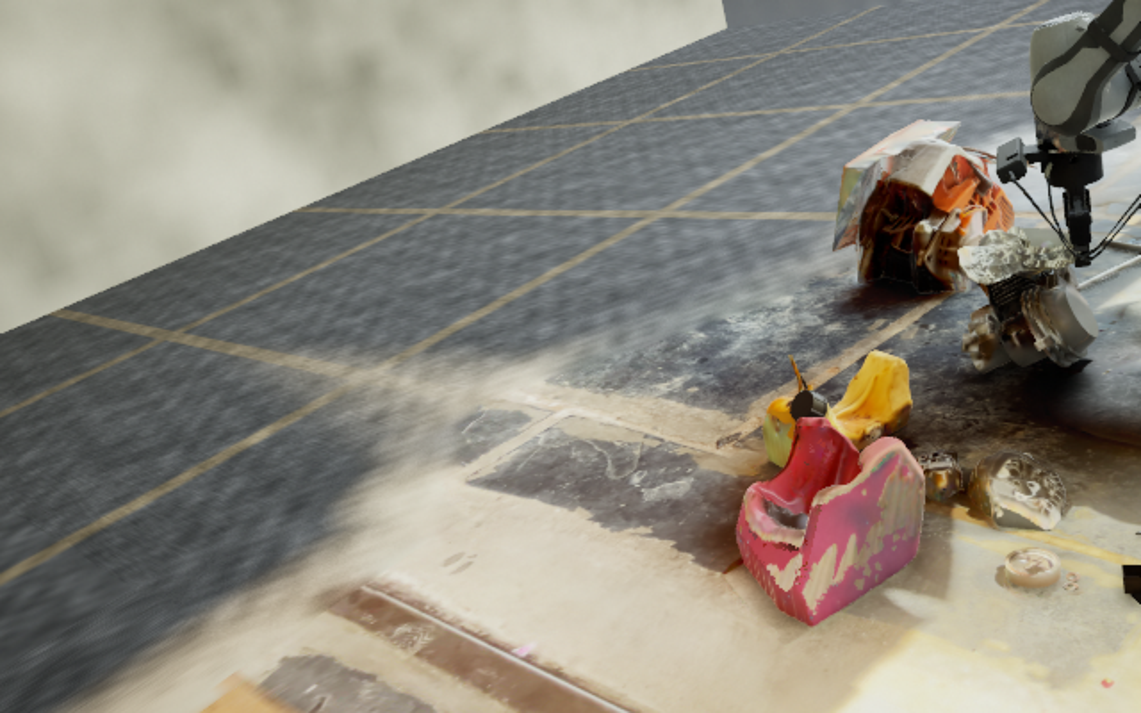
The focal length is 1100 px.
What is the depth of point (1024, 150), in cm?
157.8
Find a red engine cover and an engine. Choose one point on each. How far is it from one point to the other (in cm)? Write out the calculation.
Red engine cover: at (872, 532), depth ≈ 129.0 cm
Engine: at (1034, 312), depth ≈ 158.3 cm
Offset across the image ≈ 41.2 cm
Depth offset = 158.3 - 129.0 = 29.3 cm
Distance = √(offset across the image² + depth offset²) = √(41.2² + 29.3²) = 50.6 cm
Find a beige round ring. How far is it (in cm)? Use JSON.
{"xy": [1034, 562], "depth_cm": 123.5}
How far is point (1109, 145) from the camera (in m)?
1.472
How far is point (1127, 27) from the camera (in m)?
1.294
